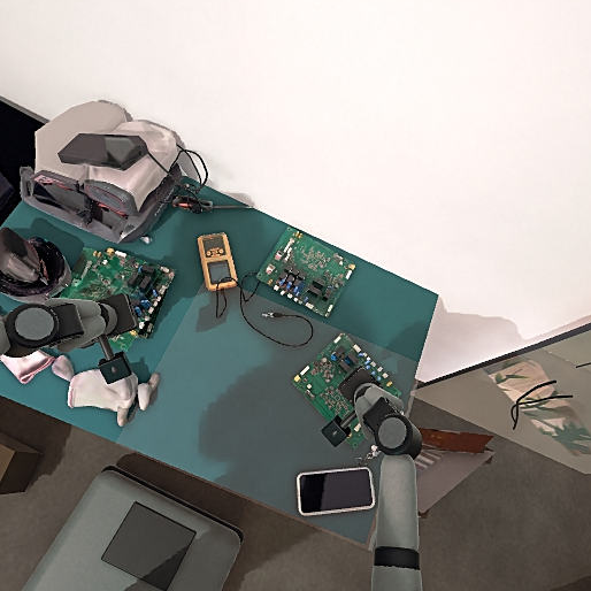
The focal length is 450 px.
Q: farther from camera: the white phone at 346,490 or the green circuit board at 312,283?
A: I'd go with the green circuit board.
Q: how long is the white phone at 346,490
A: I make the white phone at 346,490 about 162 millimetres.
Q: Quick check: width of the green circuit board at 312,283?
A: roughly 204 millimetres
